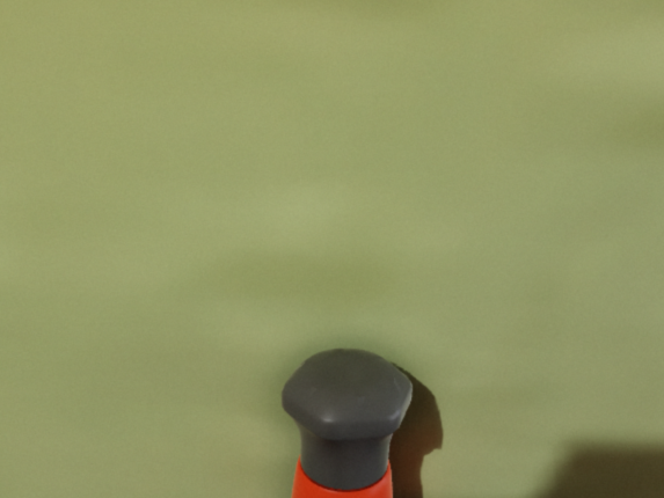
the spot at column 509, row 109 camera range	3 inches.
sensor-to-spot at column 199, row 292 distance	4 inches.
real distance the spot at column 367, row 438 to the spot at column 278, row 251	1 inch.
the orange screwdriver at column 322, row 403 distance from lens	3 inches.
